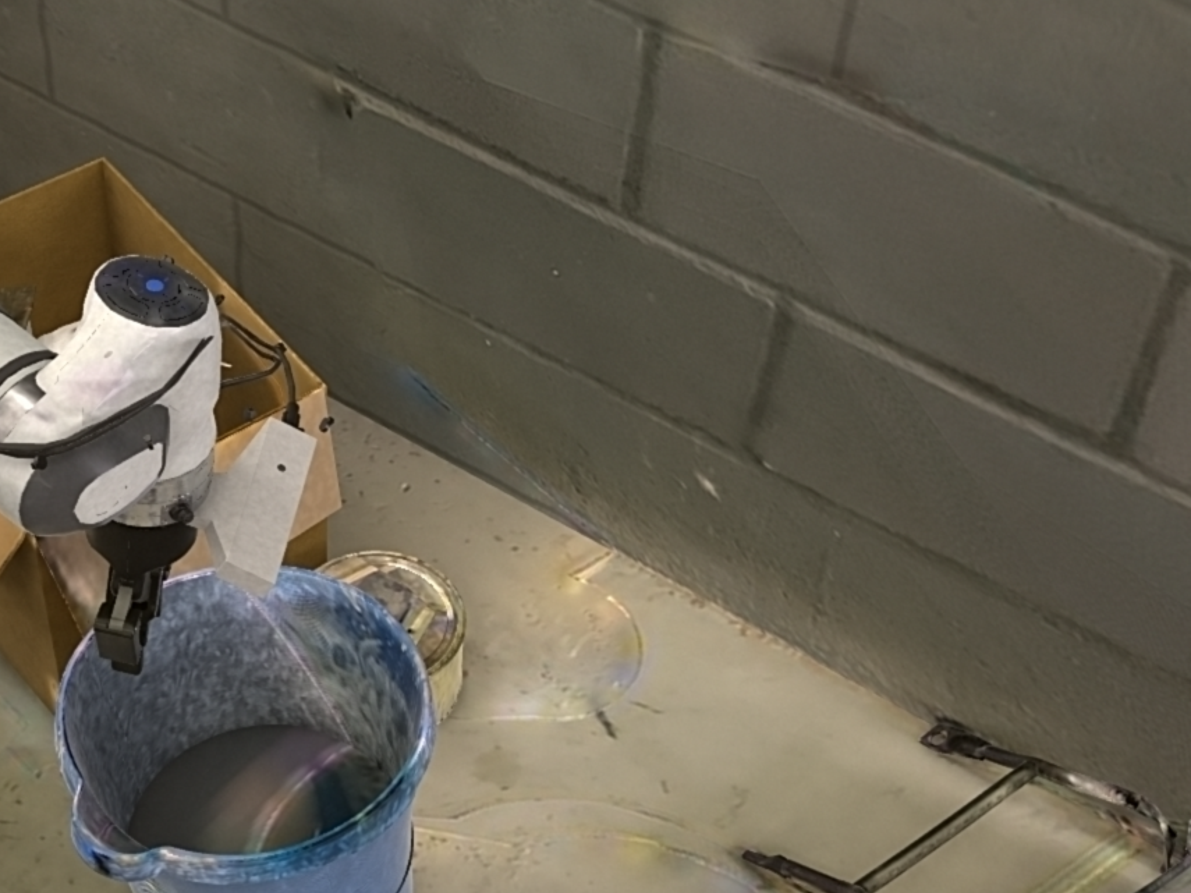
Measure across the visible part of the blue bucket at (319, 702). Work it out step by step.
Actual span ≈ 26.4 cm
Edge pixels: (59, 768), (412, 816)
Span in the image = √((412 − 59)² + (816 − 768)²) = 356 px
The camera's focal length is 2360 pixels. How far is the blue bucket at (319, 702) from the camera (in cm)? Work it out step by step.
Depth = focal length × actual span ÷ span in the image = 2360 × 26.4 ÷ 356 = 175.0 cm
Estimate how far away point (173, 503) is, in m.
1.514
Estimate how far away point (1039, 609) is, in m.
1.974
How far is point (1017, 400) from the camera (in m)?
1.833
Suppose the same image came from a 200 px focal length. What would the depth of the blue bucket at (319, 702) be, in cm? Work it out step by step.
Depth = focal length × actual span ÷ span in the image = 200 × 26.4 ÷ 356 = 14.8 cm
